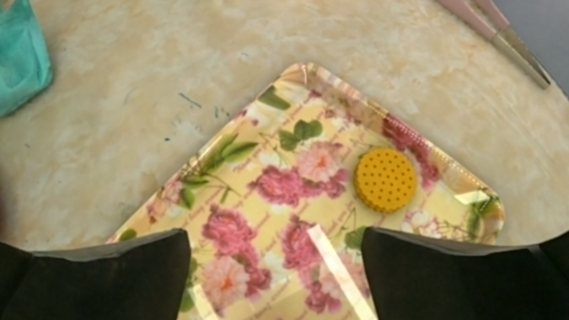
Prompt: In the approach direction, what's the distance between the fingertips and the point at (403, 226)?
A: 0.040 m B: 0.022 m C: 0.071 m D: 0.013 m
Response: C

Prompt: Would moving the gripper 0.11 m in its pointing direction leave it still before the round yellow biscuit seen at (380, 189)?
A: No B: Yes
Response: A

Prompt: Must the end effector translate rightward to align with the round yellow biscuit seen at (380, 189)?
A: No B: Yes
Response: B

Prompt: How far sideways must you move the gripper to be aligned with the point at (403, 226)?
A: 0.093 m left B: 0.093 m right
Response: B

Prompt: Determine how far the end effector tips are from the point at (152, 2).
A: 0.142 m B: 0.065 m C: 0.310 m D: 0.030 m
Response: C

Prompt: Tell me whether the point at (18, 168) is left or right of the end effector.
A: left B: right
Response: A

